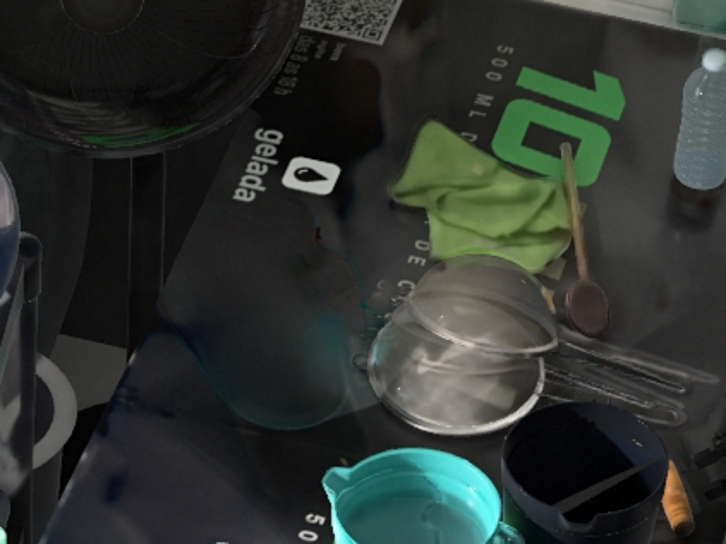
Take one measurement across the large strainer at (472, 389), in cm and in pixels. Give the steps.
Physical size ≈ 8.7 cm
Edge pixels: (457, 435), (486, 353)
Size in the image = √((486 - 457)² + (435 - 353)²) = 87 px
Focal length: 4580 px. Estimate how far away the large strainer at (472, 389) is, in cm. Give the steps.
Depth = focal length · physical size / size in the image = 4580 · 8.7 / 87 = 458.0 cm
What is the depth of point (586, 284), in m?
4.660
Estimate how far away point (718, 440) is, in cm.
438.5
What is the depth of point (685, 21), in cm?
504.7
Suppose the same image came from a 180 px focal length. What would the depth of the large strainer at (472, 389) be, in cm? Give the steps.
Depth = focal length · physical size / size in the image = 180 · 8.7 / 87 = 18.0 cm
